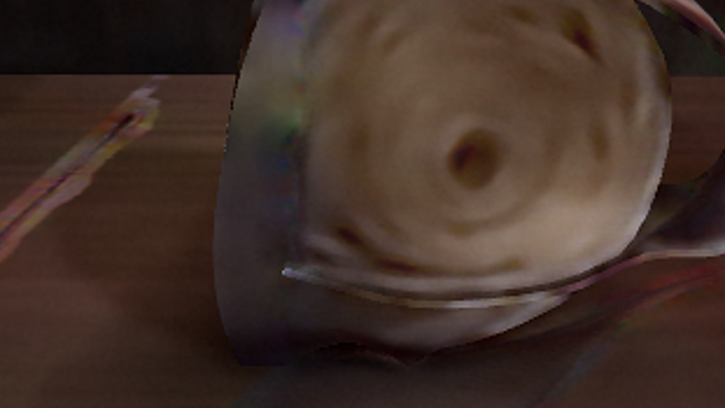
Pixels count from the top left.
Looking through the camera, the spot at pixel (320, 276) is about 28.6 cm away.
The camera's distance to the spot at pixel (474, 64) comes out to 26.8 cm.
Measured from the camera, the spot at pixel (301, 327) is 29.4 cm away.
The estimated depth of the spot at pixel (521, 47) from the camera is 26.7 cm.
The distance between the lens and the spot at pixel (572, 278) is 28.8 cm.
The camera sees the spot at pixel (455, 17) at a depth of 26.3 cm.
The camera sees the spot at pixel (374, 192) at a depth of 28.0 cm.
